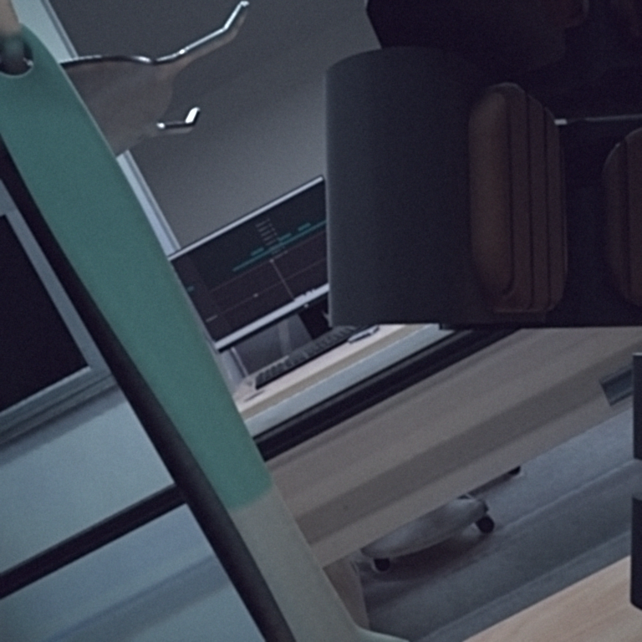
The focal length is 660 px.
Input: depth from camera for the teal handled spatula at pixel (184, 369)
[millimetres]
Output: It's about 127 millimetres away.
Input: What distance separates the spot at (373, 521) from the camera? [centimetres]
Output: The spot at (373, 521) sits about 149.2 centimetres away.
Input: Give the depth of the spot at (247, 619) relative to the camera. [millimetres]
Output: Its depth is about 1511 millimetres.
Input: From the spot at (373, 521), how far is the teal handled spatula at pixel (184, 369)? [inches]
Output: About 56.7 inches, straight-line.
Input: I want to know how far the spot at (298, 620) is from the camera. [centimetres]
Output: Roughly 13.0 centimetres from the viewpoint.
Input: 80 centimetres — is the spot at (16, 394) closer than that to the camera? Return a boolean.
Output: False
